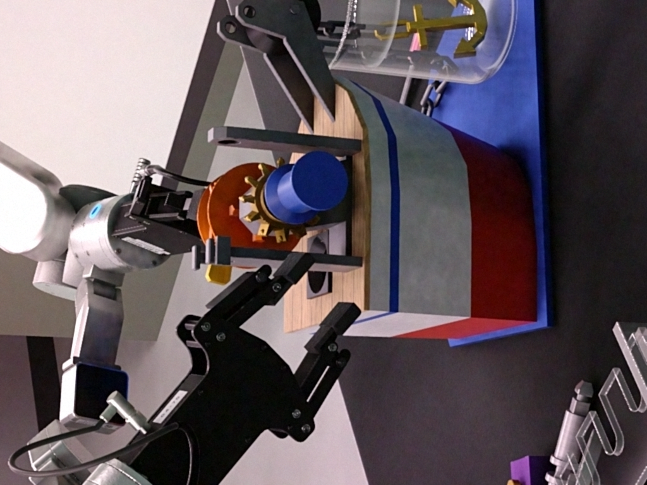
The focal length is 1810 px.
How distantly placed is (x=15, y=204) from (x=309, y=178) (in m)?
0.464

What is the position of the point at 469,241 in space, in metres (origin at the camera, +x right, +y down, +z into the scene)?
(0.085, -0.001, 1.064)

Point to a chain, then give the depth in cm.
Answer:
(436, 85), 122.4 cm

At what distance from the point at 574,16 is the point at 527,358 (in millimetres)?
208

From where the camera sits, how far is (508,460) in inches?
44.08

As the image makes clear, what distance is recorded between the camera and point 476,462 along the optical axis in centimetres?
116.3

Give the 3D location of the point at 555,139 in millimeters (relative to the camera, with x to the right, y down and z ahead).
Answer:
(139, -62, 1086)

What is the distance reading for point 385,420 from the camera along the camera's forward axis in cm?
131.3

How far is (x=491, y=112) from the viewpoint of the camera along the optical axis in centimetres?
115.8

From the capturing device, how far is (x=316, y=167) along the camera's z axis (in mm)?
969

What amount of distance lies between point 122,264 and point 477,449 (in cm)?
30.3

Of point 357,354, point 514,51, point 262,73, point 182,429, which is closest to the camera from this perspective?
point 182,429

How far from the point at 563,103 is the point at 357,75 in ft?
1.161

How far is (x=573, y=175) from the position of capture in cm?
106.1

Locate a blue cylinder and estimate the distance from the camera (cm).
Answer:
(302, 200), 96.4 cm

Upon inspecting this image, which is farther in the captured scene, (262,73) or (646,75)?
(262,73)

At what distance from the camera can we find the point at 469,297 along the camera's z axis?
106.0cm

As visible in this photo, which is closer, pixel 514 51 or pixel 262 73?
pixel 514 51

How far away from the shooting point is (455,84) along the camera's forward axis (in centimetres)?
121.5
